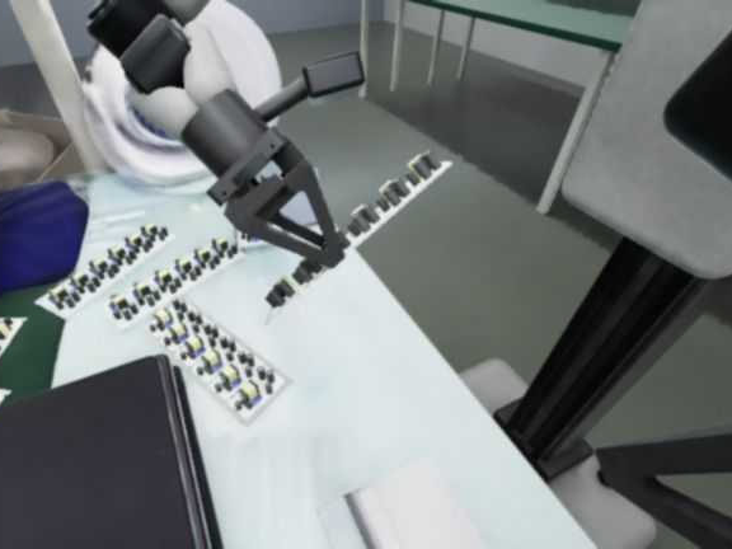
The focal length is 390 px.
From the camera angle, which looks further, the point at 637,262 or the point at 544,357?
the point at 544,357

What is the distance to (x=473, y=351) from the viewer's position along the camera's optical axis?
1363 mm

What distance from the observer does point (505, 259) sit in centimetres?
173.0

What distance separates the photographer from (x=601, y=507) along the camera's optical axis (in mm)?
842

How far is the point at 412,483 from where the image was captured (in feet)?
1.071

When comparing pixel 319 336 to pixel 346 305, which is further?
pixel 346 305

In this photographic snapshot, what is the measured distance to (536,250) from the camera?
5.856 feet

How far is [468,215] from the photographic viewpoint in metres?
1.971

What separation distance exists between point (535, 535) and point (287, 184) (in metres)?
0.320

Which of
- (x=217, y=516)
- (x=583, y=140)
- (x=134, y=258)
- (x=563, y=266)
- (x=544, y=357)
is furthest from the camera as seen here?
(x=563, y=266)

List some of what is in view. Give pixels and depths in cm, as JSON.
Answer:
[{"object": "long black slab", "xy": [201, 526], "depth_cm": 25.7}, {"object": "dark blue cloth", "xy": [48, 230], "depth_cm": 54.5}, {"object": "circuit board panel", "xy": [182, 280], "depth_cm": 48.6}]

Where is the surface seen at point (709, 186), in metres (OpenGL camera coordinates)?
(0.266, 0.069, -0.331)

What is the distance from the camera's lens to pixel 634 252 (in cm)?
53.1

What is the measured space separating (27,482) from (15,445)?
0.036m

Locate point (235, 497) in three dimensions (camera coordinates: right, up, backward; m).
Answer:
(-0.108, -0.184, -0.309)

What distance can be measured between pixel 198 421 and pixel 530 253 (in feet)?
5.503

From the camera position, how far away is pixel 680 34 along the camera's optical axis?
317 mm

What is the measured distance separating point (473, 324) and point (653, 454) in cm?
135.9
